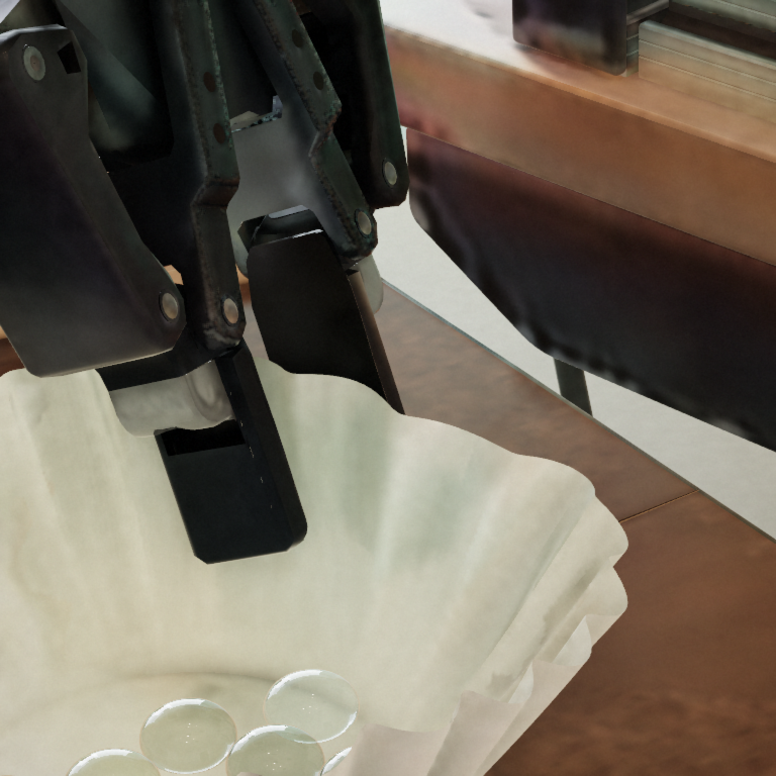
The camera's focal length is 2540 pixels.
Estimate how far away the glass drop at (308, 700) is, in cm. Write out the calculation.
Real size ≈ 1.7 cm
Endpoints: (270, 687), (357, 718)
Size in the image = √((357 − 270)² + (718 − 687)²) = 92 px
Depth = focal length × real size / size in the image = 2540 × 1.7 / 92 = 46.9 cm
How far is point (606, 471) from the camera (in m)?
0.560
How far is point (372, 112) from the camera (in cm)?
49.8
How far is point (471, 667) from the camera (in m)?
0.472
